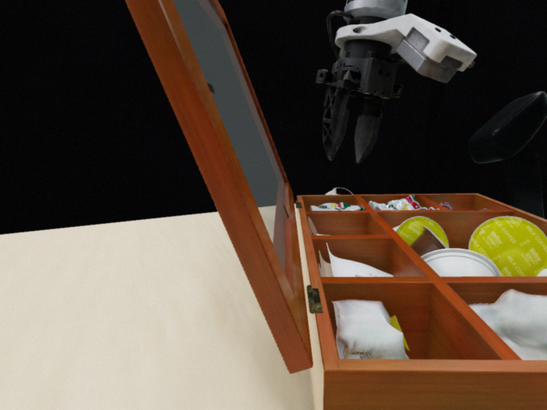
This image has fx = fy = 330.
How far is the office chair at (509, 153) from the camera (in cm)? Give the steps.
Real size: about 10.8 cm
Edges: (470, 153), (537, 154)
Size in the image = sqrt((537 - 470)^2 + (154 - 153)^2) = 67 px
Distance = focal length * real size / size in the image = 330 * 10.8 / 67 = 53.2 cm
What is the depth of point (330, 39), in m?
0.367
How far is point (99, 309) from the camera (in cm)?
23.9
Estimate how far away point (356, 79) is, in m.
0.326
